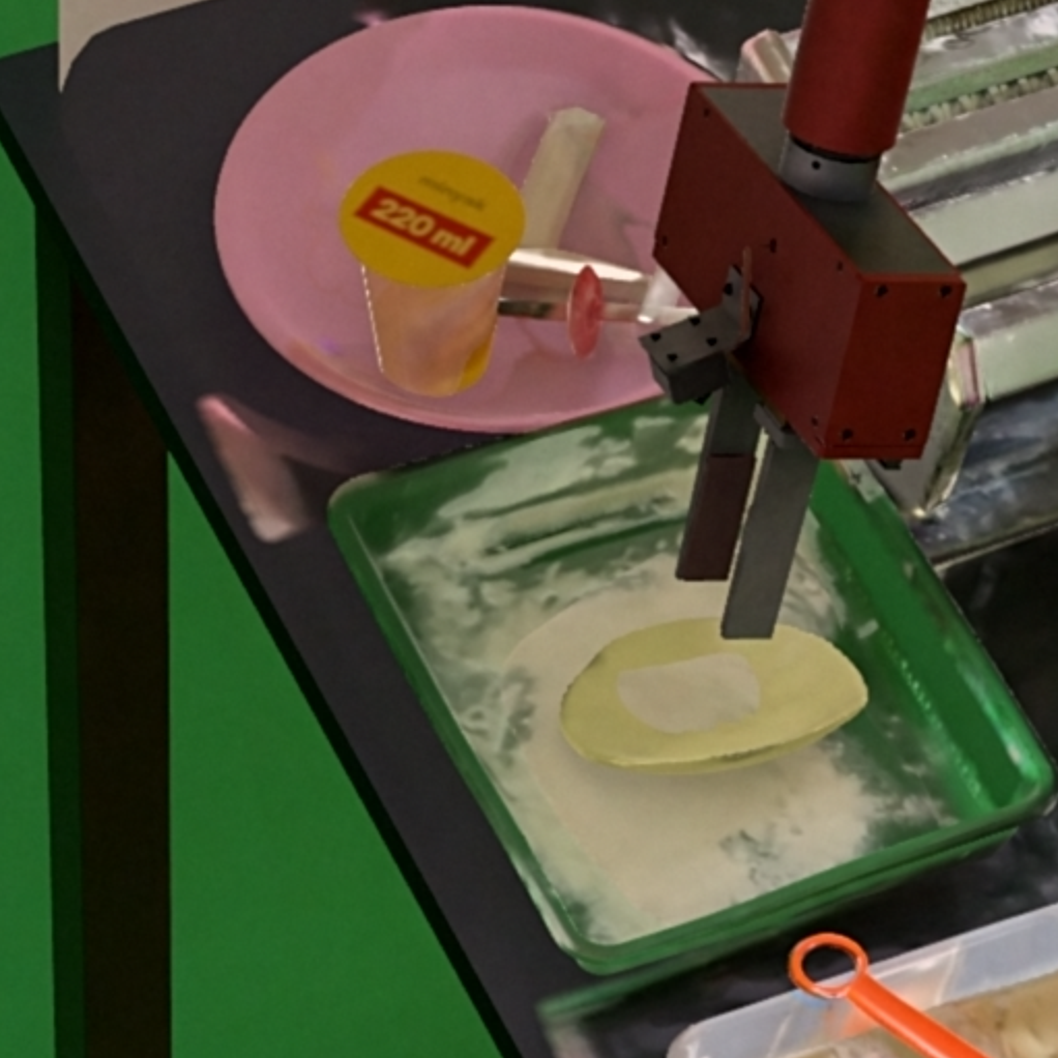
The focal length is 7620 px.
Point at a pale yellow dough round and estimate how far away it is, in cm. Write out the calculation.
Location: (808, 671)
Opposite edges: (563, 695), (867, 695)
Apparent size = 867 - 563 = 304 px
True size ≈ 11.8 cm
Distance from the camera = focal length × true size / apparent size = 7620 × 11.8 / 304 = 295.8 cm
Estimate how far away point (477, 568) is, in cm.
299.1
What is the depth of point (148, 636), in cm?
339.1
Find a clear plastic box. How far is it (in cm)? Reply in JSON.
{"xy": [938, 963], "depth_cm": 282.1}
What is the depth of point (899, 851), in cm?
284.3
